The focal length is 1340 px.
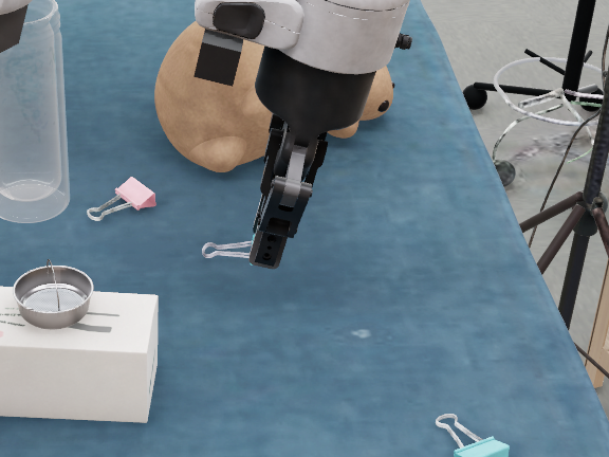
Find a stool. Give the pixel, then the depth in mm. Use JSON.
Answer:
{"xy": [579, 30], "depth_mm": 2503}

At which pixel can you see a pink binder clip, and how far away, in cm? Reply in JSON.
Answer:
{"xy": [135, 199], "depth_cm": 108.8}

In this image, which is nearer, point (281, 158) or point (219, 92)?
point (281, 158)

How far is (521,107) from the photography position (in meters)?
2.470

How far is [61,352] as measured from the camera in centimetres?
84.8

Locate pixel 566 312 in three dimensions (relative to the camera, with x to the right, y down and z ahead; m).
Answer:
(0.392, 0.126, 1.997)

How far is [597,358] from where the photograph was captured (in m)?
2.072

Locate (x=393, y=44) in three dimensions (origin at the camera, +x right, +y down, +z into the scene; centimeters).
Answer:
(5.7, -11.7, 85.4)

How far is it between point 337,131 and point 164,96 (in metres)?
0.155

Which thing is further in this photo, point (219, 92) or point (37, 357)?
point (219, 92)

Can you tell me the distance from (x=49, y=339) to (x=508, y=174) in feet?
5.878

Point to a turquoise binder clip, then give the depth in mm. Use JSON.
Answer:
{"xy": [473, 450], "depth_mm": 867}

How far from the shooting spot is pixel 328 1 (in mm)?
810

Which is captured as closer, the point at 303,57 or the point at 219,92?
the point at 303,57

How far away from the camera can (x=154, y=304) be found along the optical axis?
0.890 meters

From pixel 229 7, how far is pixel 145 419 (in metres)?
0.272

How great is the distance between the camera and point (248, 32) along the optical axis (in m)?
0.833

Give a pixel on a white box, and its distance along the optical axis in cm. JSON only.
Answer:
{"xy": [117, 373], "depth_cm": 85.8}

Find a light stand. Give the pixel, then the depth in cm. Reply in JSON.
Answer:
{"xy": [578, 218], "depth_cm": 186.2}

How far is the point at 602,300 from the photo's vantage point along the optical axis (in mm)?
2033

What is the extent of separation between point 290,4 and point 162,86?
34.8 cm

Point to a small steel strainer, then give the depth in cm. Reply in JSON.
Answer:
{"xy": [44, 300], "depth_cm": 87.9}

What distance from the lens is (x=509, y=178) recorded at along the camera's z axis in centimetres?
255.2
